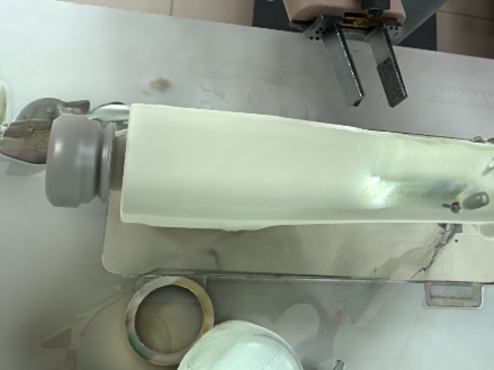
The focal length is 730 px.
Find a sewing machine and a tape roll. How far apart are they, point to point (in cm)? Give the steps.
Sewing machine: pixel (403, 216), depth: about 68.5 cm
Tape roll: pixel (164, 360), depth: about 76.4 cm
Offset across the image: about 29.2 cm
Depth offset = 76.4 - 68.5 = 7.9 cm
Straight-line distance = sqrt(offset across the image^2 + depth offset^2) = sqrt(29.2^2 + 7.9^2) = 30.2 cm
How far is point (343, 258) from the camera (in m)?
0.866
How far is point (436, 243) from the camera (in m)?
0.905
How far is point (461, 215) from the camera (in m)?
0.698
